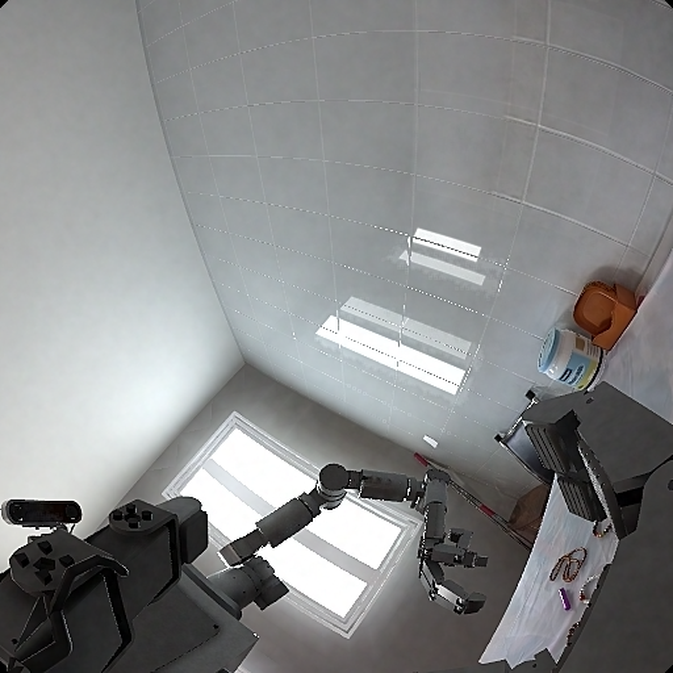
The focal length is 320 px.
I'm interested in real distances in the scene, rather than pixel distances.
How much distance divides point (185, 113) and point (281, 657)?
271.5cm

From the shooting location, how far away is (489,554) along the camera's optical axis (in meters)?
1.439

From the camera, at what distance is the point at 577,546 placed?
41.5 centimetres

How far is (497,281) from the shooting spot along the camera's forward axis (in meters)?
0.875

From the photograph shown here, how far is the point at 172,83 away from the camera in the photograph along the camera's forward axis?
963mm

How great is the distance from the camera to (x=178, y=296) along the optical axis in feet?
5.706

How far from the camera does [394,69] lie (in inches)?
23.94

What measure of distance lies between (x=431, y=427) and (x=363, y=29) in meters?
1.704

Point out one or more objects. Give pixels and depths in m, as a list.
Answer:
- white jar (584, 371): 0.705 m

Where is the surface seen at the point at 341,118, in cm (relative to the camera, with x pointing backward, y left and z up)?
(-79.0, -1.3, 62.8)

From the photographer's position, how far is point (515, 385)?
1090 mm

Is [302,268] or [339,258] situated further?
[302,268]

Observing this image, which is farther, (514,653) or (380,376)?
(380,376)

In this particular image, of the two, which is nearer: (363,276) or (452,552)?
(452,552)

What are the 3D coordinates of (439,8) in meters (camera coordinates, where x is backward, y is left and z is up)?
(-0.435, -0.234, 0.742)

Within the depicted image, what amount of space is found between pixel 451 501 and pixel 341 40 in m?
2.202

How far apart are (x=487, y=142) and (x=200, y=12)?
1093 mm

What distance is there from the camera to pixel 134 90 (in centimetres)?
96.8
